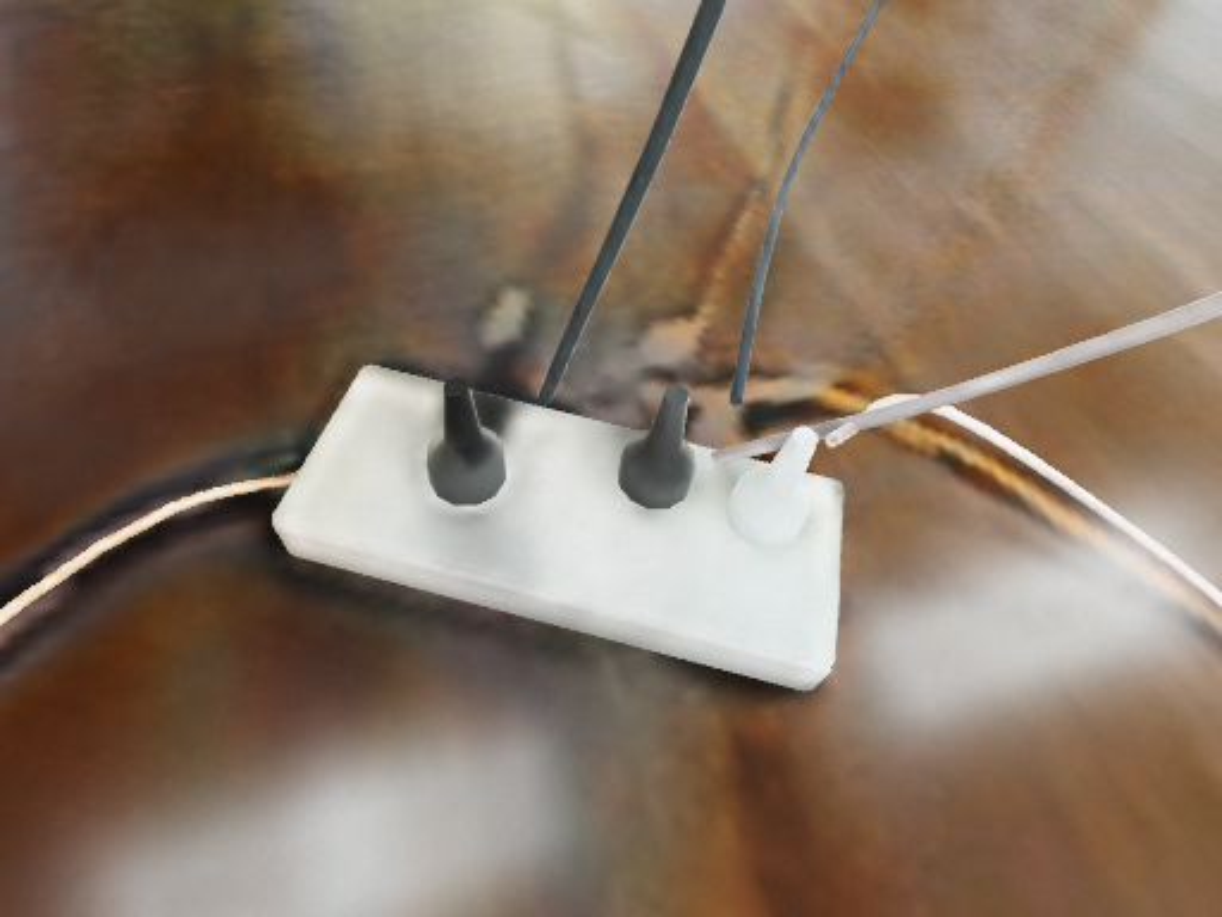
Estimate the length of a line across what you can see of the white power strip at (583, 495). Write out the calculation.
True size ≈ 24.3 cm
Endpoints: (324, 427), (839, 564)
Size in pixels = √((839 − 324)² + (564 − 427)²) = 533 px
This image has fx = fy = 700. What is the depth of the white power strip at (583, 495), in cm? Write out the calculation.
Depth = focal length × true size ÷ size in pixels = 700 × 24.3 ÷ 533 = 31.9 cm
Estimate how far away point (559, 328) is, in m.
0.42
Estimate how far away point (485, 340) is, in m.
0.41
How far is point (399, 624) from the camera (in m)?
0.31
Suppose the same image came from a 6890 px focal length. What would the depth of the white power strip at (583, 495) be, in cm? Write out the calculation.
Depth = focal length × true size ÷ size in pixels = 6890 × 24.3 ÷ 533 = 314.1 cm
